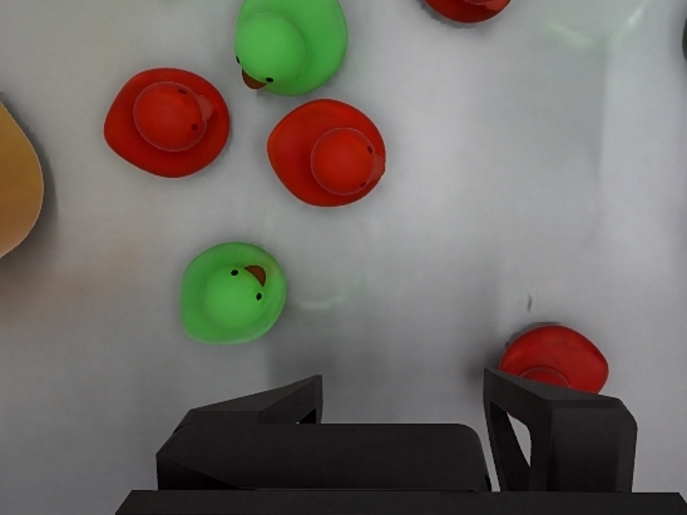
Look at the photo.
1. Tell me how wide the green rubber duck at (x=235, y=295) is. Tell me briefly.
Roughly 4.9 cm.
